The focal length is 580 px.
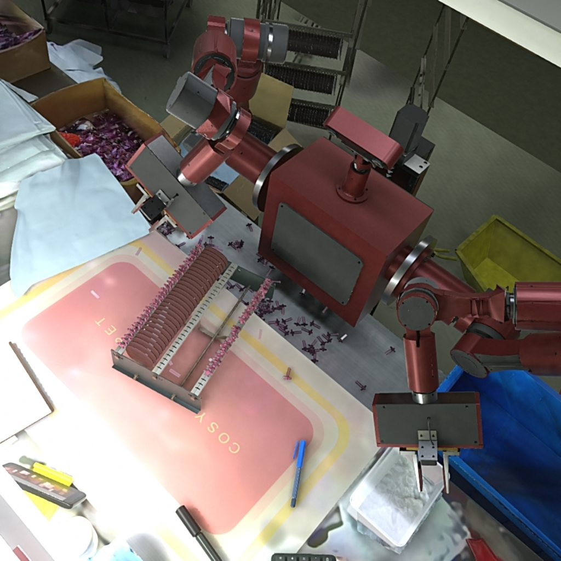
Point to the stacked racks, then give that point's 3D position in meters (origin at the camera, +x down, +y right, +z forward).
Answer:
[331,47], at (-0.824, 0.179, 2.036)

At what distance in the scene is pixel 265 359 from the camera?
119.4 cm

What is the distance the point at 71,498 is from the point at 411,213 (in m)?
0.828

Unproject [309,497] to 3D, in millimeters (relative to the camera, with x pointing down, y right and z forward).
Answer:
(393, 53, 1042)

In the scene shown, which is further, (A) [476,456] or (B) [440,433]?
(A) [476,456]

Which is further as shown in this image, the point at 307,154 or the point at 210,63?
the point at 307,154

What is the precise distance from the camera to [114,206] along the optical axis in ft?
4.500

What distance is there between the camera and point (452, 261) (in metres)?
2.671

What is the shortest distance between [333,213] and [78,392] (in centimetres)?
60.8

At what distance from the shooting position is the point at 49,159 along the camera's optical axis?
1.380 metres

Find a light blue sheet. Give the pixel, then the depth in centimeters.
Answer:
[62, 210], 133.7 centimeters

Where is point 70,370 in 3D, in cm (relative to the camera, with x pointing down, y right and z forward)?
(17.5, -40.8, 112.1)

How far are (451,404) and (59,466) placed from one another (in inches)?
26.72

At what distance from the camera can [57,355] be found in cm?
113.5

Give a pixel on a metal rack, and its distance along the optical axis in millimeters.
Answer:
(130, 366), 1109 millimeters

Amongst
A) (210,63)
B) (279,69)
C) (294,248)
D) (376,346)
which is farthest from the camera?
(279,69)

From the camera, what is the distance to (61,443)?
1.038m

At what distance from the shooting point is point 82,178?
4.590ft

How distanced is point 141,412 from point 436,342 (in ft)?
5.224

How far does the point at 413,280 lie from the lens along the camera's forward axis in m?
0.926
